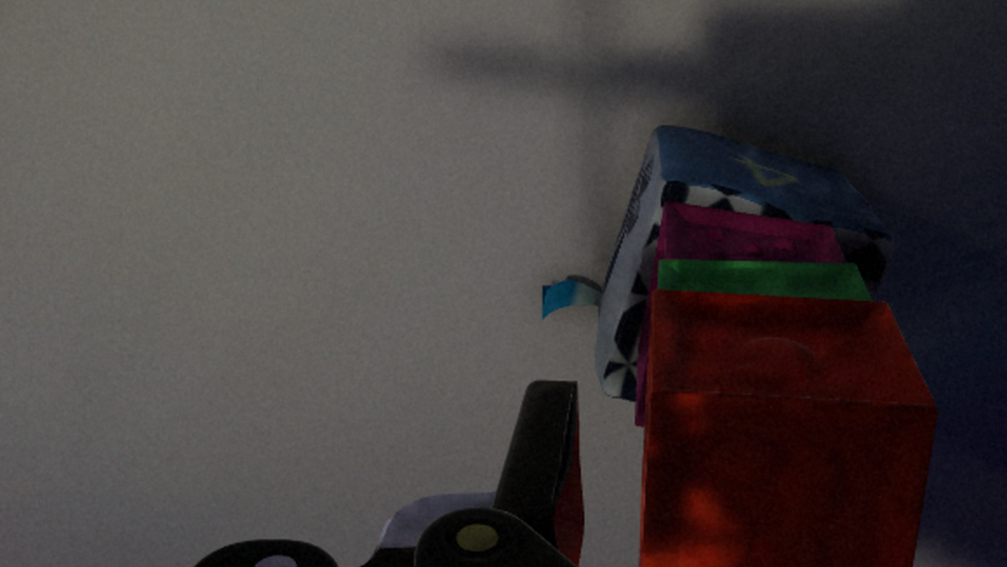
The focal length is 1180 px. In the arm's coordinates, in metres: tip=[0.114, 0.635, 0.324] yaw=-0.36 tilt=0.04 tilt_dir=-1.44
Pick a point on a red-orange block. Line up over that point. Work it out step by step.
Red-orange block: pixel (825, 527)
Going straight down, the gripper lands at: (736, 31)
Gap right in the image ≈ 0.003 m
Gap up in the image ≈ -0.054 m
Image right, in the arm's axes = (cos(yaw), sin(yaw)) = (cos(-0.36), sin(-0.36)) = (0.936, -0.352)
Image up, in the arm's axes = (-sin(yaw), cos(yaw)) = (0.352, 0.936)
Move = gap right × image right + gap up × image up = 0.003 × (0.936, -0.352) + (-0.054) × (0.352, 0.936) = (-0.016, -0.052) m
Target = tip + move = (0.114, 0.635) + (-0.016, -0.052) = (0.098, 0.583) m
Length of the move = √((-0.016)² + (-0.052)²) = 0.054 m
Lined up before moving (within 0.02 m)? 0.054 ≥ 0.02, so no
